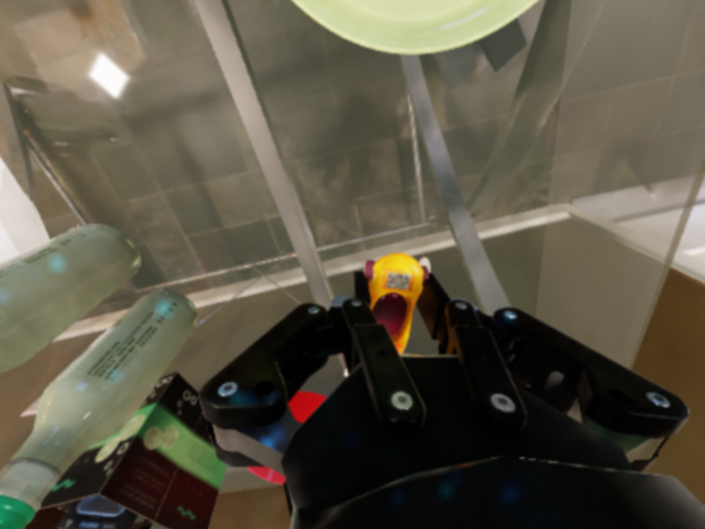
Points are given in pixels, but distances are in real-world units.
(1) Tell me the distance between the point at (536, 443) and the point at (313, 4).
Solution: 20.1 cm
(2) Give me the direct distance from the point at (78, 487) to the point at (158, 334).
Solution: 13.7 cm
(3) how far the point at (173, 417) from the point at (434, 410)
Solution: 29.3 cm
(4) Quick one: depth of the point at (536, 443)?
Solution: 6.7 cm
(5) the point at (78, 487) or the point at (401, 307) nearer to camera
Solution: the point at (401, 307)
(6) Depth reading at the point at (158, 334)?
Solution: 20.2 cm
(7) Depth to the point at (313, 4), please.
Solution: 15.1 cm
